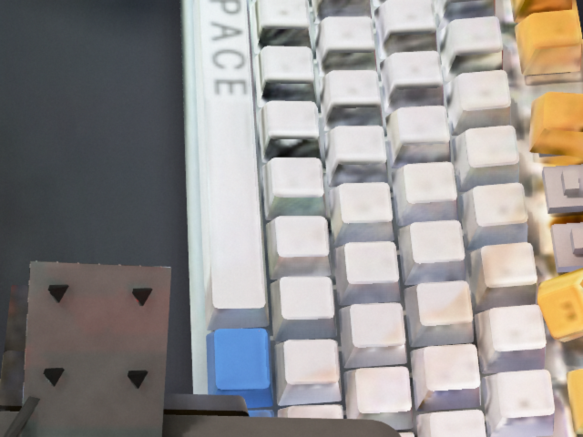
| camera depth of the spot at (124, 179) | 45 centimeters |
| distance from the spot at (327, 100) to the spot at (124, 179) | 7 centimeters |
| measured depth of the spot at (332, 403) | 40 centimeters |
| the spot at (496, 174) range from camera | 42 centimeters |
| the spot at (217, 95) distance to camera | 43 centimeters |
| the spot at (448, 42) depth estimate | 44 centimeters |
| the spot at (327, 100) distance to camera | 43 centimeters |
